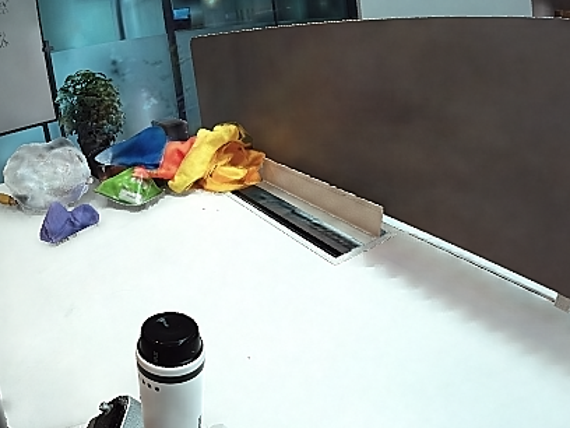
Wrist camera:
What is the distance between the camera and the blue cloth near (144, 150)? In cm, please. About 90.0 cm.
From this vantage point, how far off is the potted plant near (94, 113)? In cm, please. About 95.4 cm.
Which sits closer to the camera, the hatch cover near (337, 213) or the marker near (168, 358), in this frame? The marker.
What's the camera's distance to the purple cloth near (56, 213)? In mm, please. About 725 mm.
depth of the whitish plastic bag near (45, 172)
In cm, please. About 78.2 cm.
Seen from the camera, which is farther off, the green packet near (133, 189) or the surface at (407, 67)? The green packet near (133, 189).
